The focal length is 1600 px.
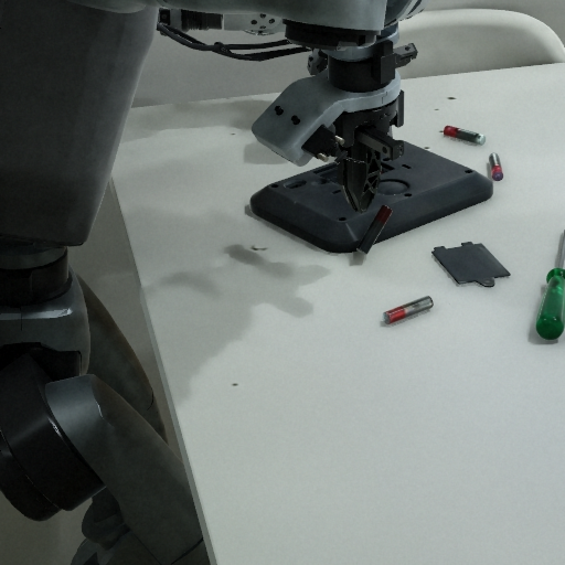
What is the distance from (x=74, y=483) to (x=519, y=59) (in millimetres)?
740

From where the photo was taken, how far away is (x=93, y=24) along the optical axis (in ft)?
3.831

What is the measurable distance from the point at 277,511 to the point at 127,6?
0.355 metres

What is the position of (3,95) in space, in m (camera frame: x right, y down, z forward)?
(-0.205, -0.138, 1.181)

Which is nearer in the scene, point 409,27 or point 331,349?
point 331,349

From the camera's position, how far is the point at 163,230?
1.384 m

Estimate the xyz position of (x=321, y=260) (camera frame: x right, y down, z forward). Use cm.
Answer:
(3.2, -1.8, 132.0)

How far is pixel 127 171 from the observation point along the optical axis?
150.0cm

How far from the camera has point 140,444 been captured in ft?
4.190

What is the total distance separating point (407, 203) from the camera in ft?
4.488

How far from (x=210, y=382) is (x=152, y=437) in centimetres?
17.0

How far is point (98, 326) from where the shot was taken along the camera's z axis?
1483mm

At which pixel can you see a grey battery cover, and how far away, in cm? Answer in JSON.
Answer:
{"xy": [486, 269], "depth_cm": 128.9}

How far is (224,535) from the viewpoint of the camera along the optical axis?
99.0 centimetres

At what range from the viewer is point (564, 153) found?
1.500 meters

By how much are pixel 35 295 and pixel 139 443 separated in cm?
15.4

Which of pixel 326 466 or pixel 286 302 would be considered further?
pixel 286 302

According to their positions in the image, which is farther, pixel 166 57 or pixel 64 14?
pixel 166 57
